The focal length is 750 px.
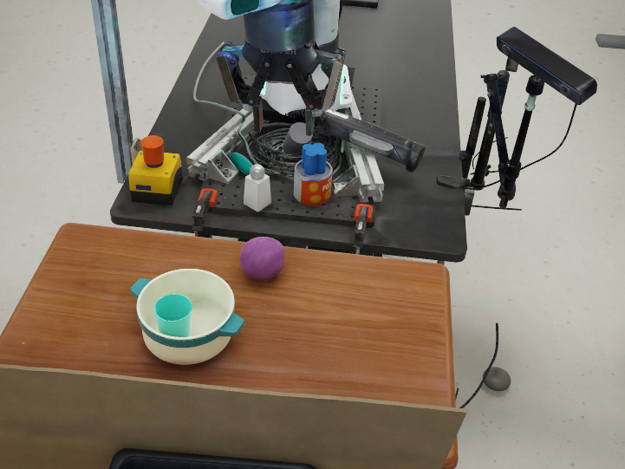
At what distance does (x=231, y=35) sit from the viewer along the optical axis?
177.3 cm

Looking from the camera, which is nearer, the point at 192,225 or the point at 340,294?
the point at 340,294

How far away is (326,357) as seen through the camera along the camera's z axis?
0.988 meters

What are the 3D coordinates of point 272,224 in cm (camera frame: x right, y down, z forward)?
(-6.7, -1.7, 125.5)

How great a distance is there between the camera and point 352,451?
2.769ft

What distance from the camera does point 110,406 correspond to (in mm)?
796

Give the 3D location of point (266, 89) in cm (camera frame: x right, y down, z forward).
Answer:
(-8.7, -27.4, 141.7)

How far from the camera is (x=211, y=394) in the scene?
0.754 m

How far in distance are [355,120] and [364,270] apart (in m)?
0.343

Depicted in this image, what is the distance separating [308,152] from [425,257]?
25.9cm

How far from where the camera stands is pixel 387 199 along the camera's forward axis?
1320mm

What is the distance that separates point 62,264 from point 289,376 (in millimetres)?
385

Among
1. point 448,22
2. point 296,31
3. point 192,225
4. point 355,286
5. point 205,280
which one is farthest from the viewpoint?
point 448,22

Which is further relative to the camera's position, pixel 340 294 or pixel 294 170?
pixel 294 170

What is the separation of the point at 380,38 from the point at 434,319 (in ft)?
3.125

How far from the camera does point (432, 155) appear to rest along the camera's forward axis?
143.1 cm

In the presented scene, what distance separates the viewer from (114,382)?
0.756 metres
